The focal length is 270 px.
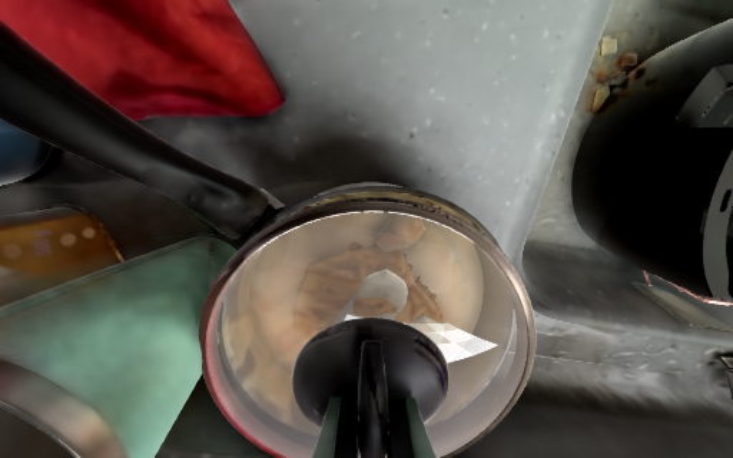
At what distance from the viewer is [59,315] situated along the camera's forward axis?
9.5cm

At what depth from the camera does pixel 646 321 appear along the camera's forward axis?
25.3 centimetres

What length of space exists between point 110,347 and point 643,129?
0.362m

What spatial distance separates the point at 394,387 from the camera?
0.116m

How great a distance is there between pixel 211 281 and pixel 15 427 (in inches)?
3.63

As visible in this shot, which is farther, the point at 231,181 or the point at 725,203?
the point at 725,203

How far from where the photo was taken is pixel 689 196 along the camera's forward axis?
19.2 cm

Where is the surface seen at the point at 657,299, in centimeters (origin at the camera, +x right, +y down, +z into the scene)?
(29.5, 7.2, 27.8)

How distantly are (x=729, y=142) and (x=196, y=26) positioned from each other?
328mm

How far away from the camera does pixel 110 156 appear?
102mm

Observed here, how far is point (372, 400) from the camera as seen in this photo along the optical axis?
10.1 cm

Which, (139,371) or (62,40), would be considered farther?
(62,40)

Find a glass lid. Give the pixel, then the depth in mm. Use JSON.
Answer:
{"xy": [433, 285], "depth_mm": 120}

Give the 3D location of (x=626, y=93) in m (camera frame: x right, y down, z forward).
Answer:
(0.241, -0.125, 0.254)

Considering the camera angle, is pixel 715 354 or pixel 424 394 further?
pixel 715 354

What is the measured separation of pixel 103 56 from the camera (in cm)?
15.4

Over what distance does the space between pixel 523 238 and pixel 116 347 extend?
252 mm

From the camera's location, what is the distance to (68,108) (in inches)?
3.65
